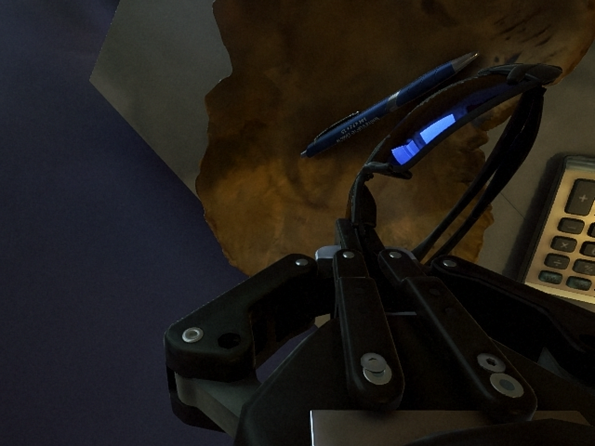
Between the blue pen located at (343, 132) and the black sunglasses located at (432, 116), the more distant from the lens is the blue pen.
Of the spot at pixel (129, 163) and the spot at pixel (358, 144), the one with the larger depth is the spot at pixel (129, 163).
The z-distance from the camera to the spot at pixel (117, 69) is 34.9 centimetres.
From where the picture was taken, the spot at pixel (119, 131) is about 40.0 centimetres away.
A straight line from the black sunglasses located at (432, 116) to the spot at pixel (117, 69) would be 34.6 centimetres long.
